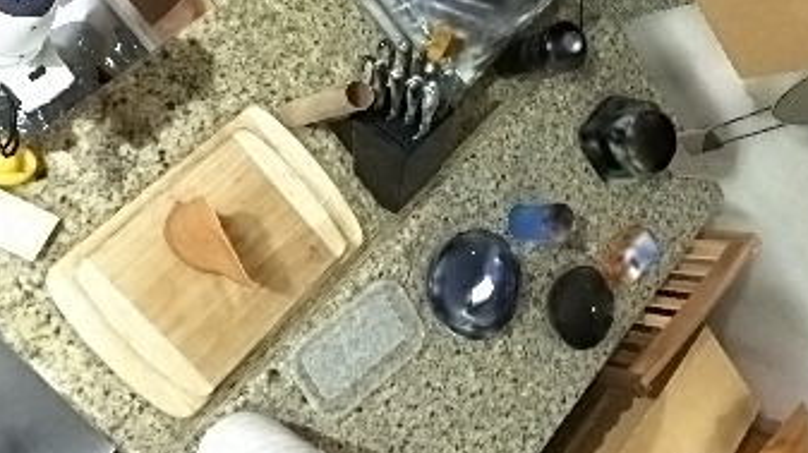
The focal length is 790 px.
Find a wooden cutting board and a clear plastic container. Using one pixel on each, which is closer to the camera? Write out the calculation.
Wooden cutting board: at (56, 276), depth ≈ 114.1 cm
Clear plastic container: at (377, 319), depth ≈ 129.9 cm
Comparison: 114.1 < 129.9
Closer to the camera: wooden cutting board
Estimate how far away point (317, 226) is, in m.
1.34
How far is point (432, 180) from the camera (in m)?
1.47
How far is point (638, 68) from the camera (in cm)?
166.6
